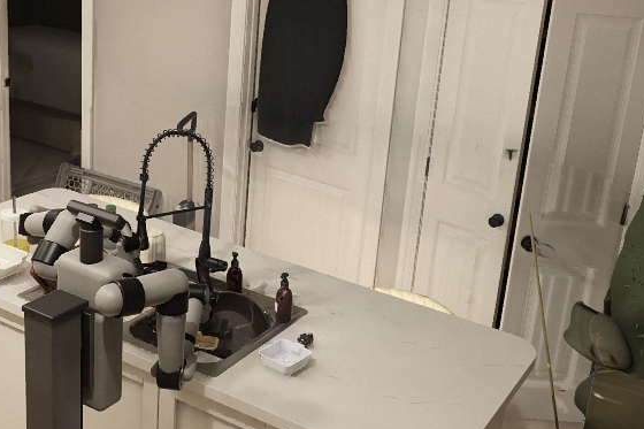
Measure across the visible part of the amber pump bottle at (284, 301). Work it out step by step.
True size: about 11.7 cm
Opposite edges: (284, 288), (284, 323)
Apparent size = 323 - 288 = 35 px
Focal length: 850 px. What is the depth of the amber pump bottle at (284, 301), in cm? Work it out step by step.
Distance from the camera = focal length * true size / apparent size = 850 * 11.7 / 35 = 284.1 cm
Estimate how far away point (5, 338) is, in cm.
294.7
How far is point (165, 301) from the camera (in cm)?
219.9
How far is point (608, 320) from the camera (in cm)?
331.9
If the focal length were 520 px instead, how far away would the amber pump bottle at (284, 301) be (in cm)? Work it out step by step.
Distance from the camera = focal length * true size / apparent size = 520 * 11.7 / 35 = 173.8 cm
